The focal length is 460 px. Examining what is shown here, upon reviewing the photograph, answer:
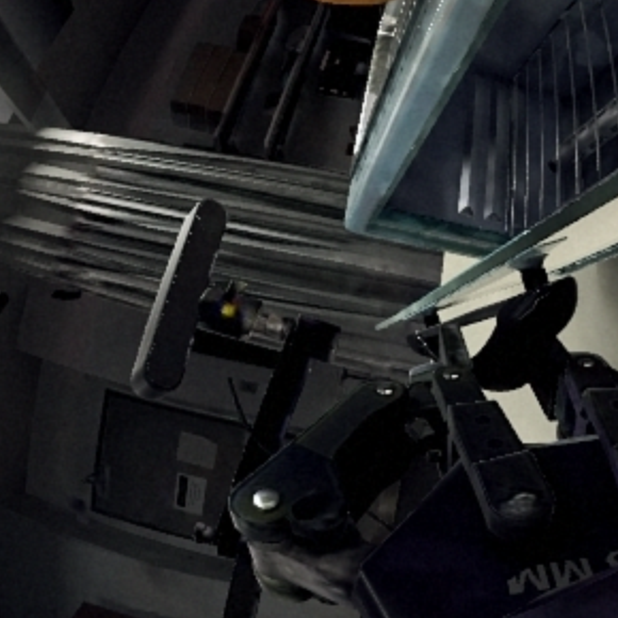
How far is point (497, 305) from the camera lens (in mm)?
127

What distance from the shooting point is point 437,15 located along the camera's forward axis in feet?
0.360

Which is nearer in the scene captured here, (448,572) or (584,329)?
(448,572)

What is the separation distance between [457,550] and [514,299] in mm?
74

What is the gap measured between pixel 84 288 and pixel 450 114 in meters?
1.885

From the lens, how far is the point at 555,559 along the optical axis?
60 mm

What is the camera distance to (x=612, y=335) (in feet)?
0.922

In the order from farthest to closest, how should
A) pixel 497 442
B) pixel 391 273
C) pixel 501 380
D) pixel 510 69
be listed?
pixel 391 273 > pixel 510 69 > pixel 501 380 > pixel 497 442

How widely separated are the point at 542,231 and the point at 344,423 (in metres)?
0.063

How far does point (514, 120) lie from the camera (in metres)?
0.308

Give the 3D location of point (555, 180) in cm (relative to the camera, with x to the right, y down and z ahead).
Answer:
(18.7, -9.9, 31.1)

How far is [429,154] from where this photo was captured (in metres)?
0.306

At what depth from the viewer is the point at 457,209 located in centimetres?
30.2

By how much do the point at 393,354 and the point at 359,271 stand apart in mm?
370

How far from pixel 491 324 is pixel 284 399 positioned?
28.0cm

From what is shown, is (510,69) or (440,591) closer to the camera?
(440,591)

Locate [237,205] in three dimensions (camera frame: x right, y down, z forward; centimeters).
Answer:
(-30.2, -42.2, 188.1)

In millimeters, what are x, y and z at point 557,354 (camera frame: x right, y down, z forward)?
(74, 15, 125)

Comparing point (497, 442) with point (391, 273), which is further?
point (391, 273)

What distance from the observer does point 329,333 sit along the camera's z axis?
0.353m

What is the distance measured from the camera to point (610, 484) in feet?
0.234

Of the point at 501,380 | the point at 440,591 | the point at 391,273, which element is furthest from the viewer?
the point at 391,273
